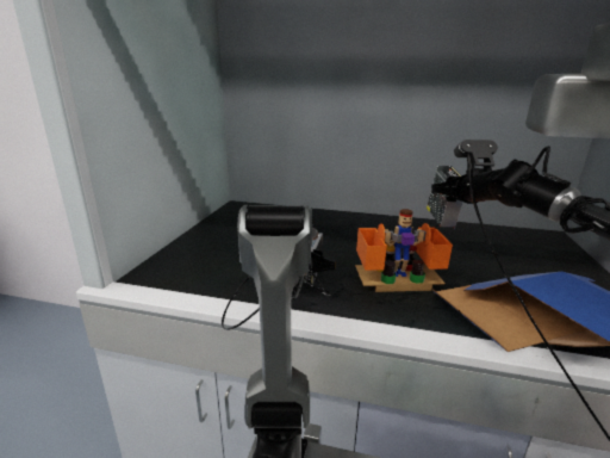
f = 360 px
How far into the scene is the orange toy at <434, 258>, counting from the camera? In centimeters, please. Format: JSON
=> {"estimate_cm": 91.4}
How far into the scene is the spot at <433, 118>, counting from the camera? In centimeters, please. Format: JSON
=> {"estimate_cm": 131.4}
How far into the scene is the spot at <286, 392>, counting from the camera? In centimeters, please. Format: JSON
=> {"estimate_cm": 51.9}
